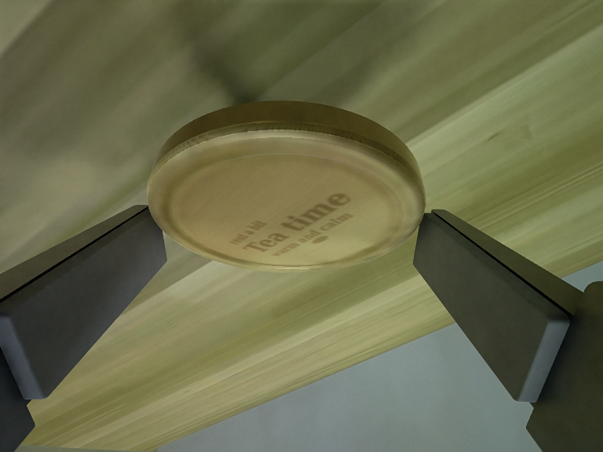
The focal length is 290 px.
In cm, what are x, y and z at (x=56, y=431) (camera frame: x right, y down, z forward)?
(-30.1, 25.3, 36.2)

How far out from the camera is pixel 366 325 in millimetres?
321

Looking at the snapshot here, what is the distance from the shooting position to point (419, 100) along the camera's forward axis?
156 mm

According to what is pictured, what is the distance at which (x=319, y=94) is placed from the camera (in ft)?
0.47

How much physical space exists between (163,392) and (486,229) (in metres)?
0.38

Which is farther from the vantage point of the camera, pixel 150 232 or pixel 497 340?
pixel 150 232

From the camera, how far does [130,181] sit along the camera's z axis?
0.16m

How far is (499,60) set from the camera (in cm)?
14.9

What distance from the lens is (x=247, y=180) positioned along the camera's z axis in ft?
0.22

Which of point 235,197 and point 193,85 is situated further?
point 193,85

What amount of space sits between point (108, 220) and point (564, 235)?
35.1 cm

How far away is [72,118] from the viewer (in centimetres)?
13.1

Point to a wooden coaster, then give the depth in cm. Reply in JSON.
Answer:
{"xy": [286, 182], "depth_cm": 6.7}

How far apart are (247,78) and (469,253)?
118mm

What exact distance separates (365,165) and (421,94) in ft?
0.39

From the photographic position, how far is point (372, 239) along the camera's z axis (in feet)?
0.30

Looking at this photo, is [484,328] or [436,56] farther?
[436,56]

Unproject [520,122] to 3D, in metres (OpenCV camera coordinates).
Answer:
(0.132, -0.062, 0.177)
